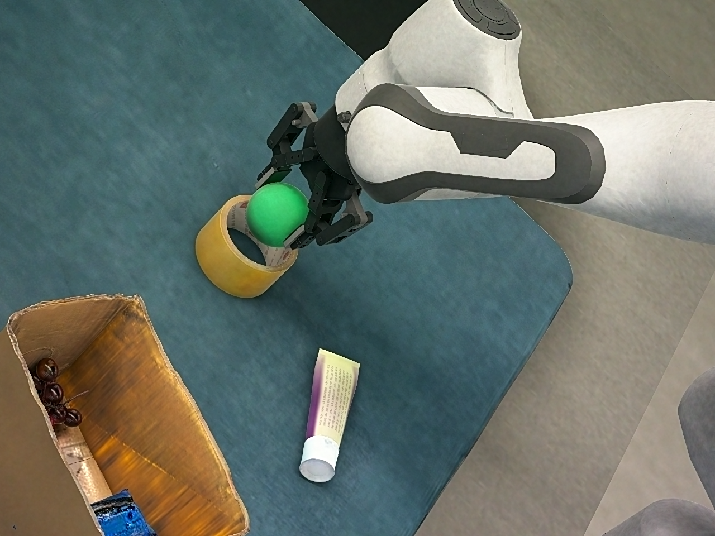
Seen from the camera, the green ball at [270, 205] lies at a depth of 1.9 m.
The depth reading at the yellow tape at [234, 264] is 1.9 m.
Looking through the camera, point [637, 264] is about 3.5 m away.
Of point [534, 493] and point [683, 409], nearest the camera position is point [683, 409].
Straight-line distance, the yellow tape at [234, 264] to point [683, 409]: 0.5 m.
